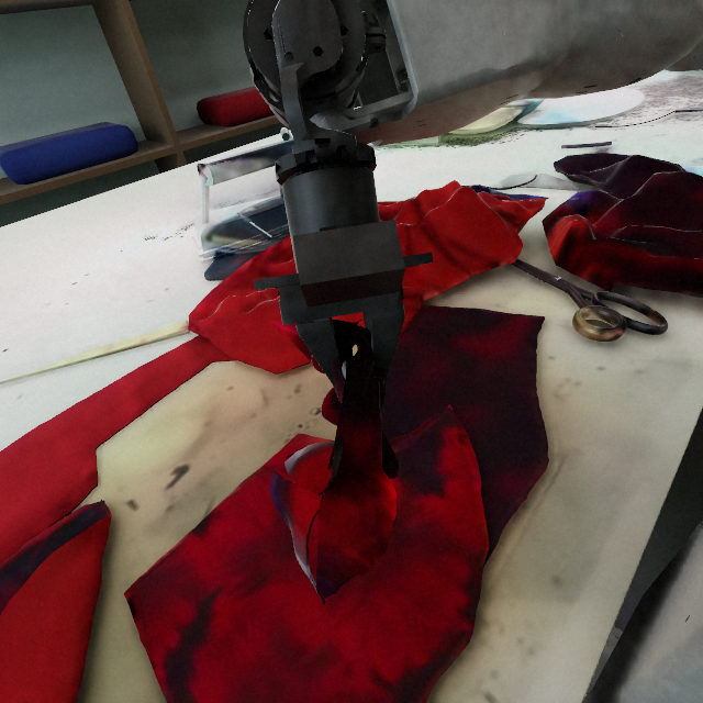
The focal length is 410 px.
farther from camera (the dark scissors seen at column 568, row 288 vs the dark maroon cut fabric seen at column 501, row 353) = The dark scissors
the pale yellow ruler seen at column 181, row 328 rearward offset from the long red fabric band seen at column 30, row 494 = 7.4 inches
pixel column 662, row 92 camera depth = 50.7 inches
pixel column 322, row 358 distance from viewpoint = 9.6 inches
